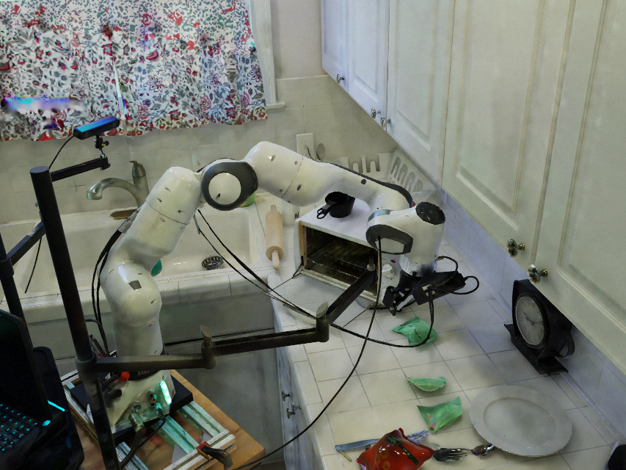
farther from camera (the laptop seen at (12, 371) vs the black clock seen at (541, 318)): the black clock
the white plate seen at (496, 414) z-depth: 1.39 m
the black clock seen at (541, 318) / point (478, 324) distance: 0.25 m
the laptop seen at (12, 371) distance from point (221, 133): 1.33 m
